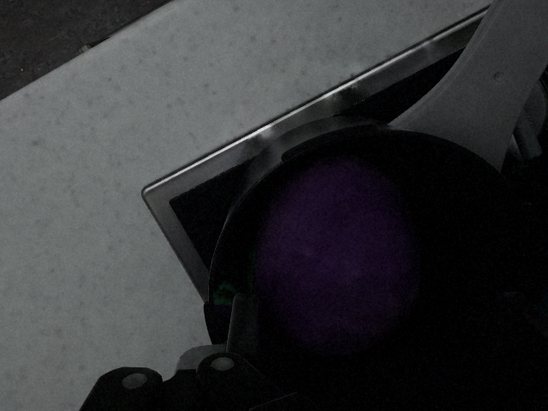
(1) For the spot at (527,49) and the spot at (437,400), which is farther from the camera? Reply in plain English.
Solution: Looks like the spot at (437,400).
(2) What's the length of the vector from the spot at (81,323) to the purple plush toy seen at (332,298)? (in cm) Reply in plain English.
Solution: About 14.6 cm, straight-line.
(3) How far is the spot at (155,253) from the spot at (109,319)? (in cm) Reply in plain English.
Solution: I'd say 4.5 cm.
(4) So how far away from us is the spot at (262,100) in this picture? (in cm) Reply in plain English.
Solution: Close to 25.3 cm.
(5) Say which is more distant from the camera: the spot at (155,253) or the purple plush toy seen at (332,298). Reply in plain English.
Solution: the spot at (155,253)
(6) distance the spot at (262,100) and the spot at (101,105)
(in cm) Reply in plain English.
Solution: They're about 7.6 cm apart.
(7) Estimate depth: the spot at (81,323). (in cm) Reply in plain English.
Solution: The spot at (81,323) sits about 28.1 cm away.
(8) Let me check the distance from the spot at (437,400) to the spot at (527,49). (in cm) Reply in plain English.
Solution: Estimated: 12.9 cm.
